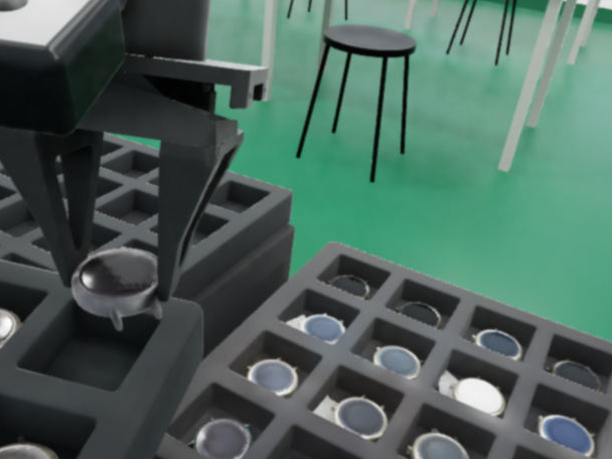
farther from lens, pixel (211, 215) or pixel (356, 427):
pixel (211, 215)
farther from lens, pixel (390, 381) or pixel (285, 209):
pixel (285, 209)
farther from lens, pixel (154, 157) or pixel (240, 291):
pixel (154, 157)
